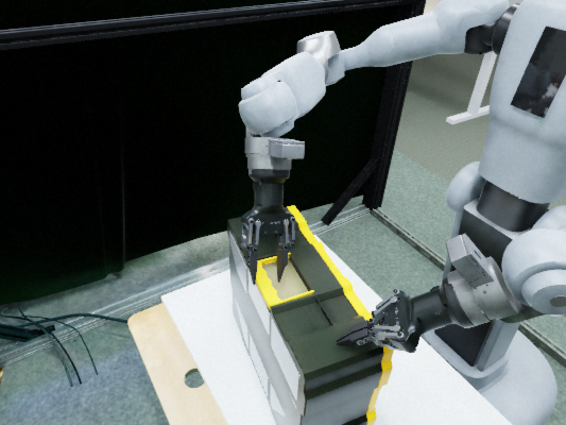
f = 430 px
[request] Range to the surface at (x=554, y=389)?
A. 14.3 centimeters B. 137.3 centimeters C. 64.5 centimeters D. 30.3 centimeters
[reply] B
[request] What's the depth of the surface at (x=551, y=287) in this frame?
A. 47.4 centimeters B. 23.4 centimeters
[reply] A
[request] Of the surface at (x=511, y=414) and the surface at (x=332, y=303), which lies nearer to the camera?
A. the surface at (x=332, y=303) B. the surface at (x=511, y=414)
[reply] A
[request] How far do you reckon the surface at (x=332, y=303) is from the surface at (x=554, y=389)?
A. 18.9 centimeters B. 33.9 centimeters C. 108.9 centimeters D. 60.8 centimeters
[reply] C
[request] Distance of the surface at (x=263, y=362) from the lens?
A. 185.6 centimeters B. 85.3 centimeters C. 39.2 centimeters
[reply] B
